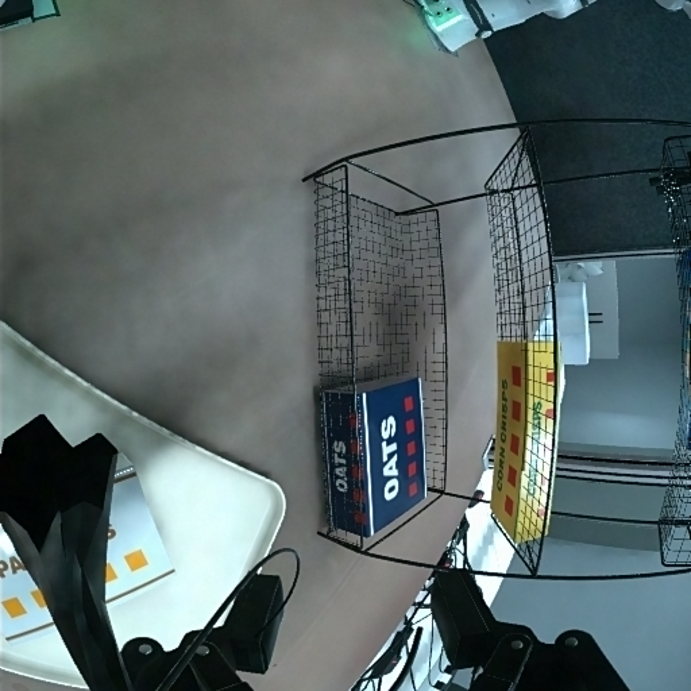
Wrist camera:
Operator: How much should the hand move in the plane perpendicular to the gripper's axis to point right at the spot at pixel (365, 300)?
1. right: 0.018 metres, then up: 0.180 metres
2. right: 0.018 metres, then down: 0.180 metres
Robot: 1. right: 0.018 metres, then up: 0.180 metres
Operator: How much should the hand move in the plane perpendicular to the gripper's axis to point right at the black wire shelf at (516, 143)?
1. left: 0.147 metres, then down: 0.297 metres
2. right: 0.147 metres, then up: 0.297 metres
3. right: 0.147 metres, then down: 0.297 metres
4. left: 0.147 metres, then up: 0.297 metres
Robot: 2. right: 0.147 metres, then up: 0.297 metres
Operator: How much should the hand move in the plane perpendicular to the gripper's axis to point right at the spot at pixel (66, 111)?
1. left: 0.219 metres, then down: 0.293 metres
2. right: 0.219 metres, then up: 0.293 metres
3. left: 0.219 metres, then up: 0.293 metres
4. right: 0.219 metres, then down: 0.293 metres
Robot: 3. left: 0.219 metres, then up: 0.293 metres
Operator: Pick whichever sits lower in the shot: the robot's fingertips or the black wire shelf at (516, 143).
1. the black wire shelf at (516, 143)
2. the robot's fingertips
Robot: 2. the robot's fingertips
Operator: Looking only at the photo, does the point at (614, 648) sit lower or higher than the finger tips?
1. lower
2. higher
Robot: 1. lower
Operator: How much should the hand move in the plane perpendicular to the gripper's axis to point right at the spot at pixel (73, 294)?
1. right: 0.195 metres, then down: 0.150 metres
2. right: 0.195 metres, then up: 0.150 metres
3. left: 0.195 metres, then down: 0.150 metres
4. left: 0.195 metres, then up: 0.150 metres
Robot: 4. left: 0.195 metres, then up: 0.150 metres
